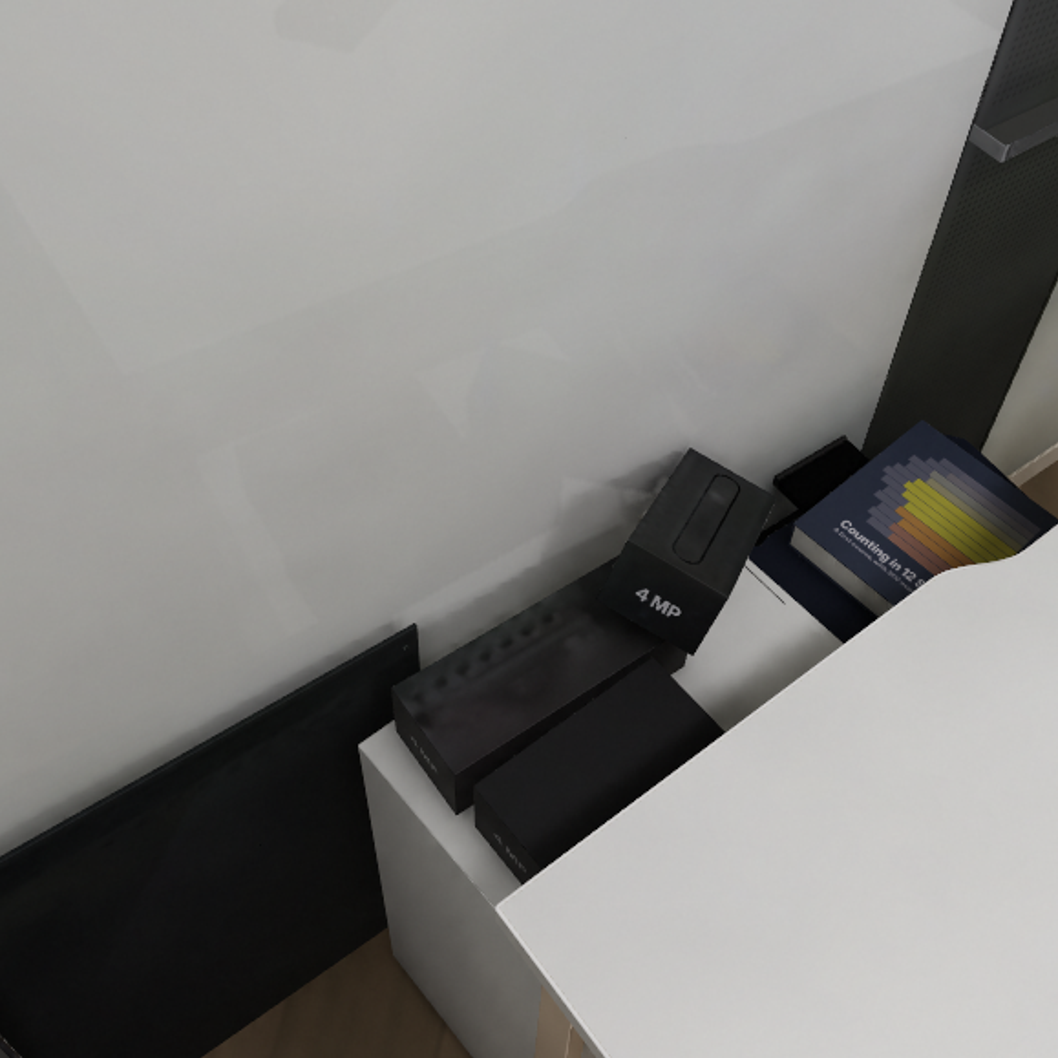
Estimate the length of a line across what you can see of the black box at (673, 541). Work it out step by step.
Physical span ≈ 10.1 cm
Edges: (639, 521), (737, 578)
Apparent span = √((737 - 639)² + (578 - 521)²) = 113 px
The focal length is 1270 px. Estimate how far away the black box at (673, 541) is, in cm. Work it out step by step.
Distance from the camera = focal length · physical span / apparent span = 1270 · 10.1 / 113 = 113.5 cm
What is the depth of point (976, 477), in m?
1.446
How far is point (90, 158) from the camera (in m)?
0.648
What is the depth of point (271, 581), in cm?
97.8
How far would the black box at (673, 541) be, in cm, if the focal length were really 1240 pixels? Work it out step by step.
Distance from the camera = focal length · physical span / apparent span = 1240 · 10.1 / 113 = 110.8 cm
